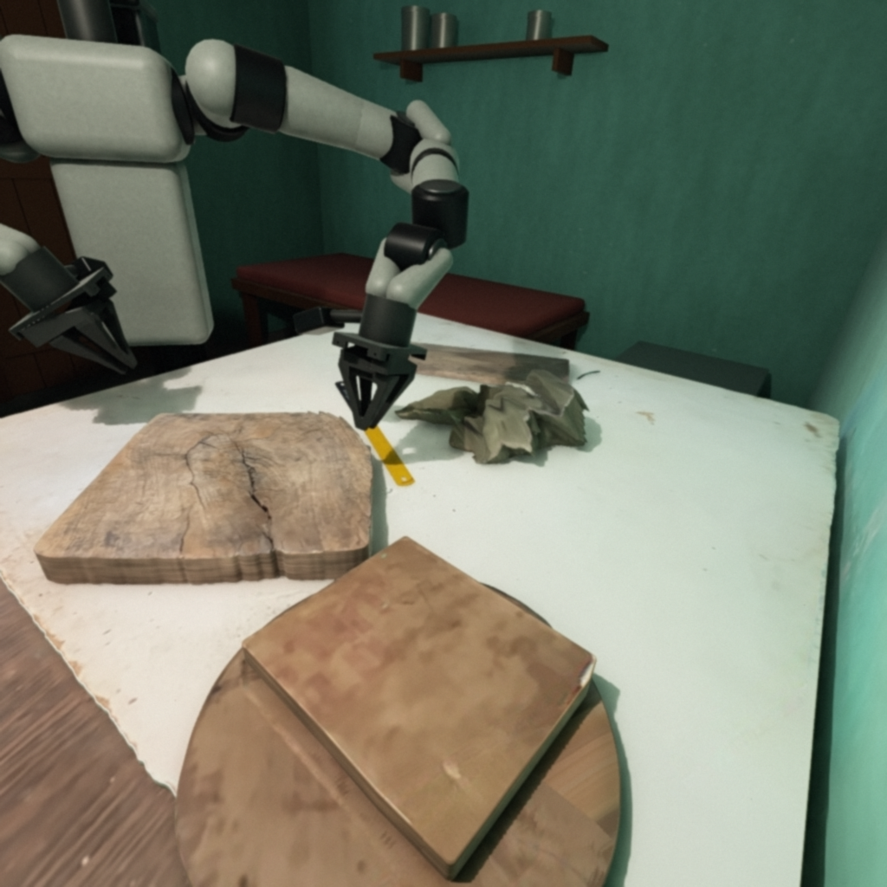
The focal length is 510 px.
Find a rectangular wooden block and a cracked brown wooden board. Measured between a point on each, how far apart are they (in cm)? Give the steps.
Rectangular wooden block: at (416, 723), depth ~ 29.8 cm
Cracked brown wooden board: at (288, 526), depth ~ 46.3 cm
Offset across the image ~ 15.4 cm
Depth offset = 46.3 - 29.8 = 16.5 cm
Straight-line distance = sqrt(offset across the image**2 + depth offset**2) = sqrt(15.4**2 + 16.5**2) = 22.6 cm
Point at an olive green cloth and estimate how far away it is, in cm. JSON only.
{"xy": [503, 419], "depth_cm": 62.3}
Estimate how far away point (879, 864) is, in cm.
25.4
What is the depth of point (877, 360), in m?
0.835
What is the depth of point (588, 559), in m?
0.493
